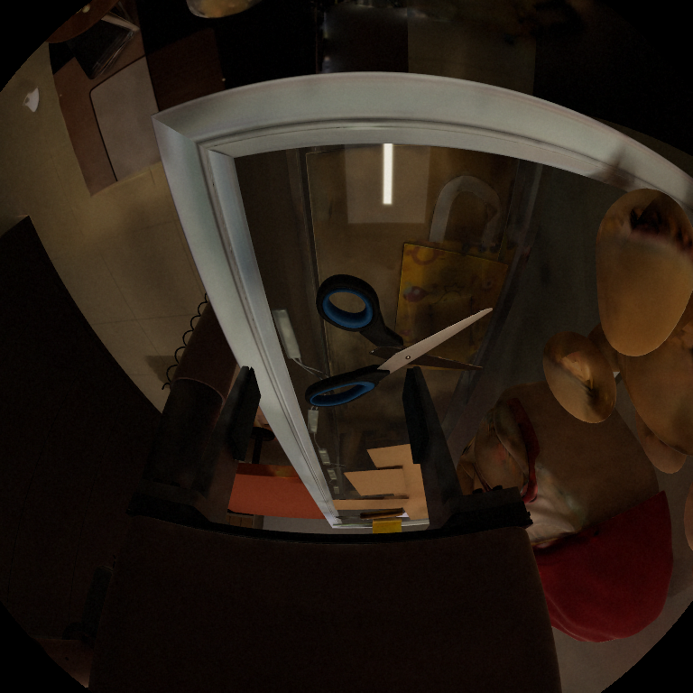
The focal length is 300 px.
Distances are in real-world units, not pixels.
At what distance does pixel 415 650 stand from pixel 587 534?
282 mm

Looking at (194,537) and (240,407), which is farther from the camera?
(240,407)

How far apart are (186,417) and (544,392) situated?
73.2 cm

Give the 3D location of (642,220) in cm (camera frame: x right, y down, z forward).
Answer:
(16.9, -7.2, 9.6)

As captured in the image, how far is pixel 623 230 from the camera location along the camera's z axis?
0.369 feet

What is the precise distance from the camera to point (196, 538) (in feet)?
0.218

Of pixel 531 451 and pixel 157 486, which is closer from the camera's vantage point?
pixel 157 486

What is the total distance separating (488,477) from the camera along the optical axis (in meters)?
0.293

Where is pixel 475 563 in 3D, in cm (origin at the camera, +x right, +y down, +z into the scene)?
(3.6, 6.0, 6.1)

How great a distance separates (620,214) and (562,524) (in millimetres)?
291

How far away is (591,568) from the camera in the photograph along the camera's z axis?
0.522 ft

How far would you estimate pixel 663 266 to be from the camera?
89 millimetres

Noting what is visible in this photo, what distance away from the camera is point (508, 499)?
0.079 m

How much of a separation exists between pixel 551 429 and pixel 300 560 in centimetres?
31.2

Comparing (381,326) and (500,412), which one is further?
(500,412)

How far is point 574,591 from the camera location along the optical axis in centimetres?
16.8

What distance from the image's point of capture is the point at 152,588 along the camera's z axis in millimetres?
50
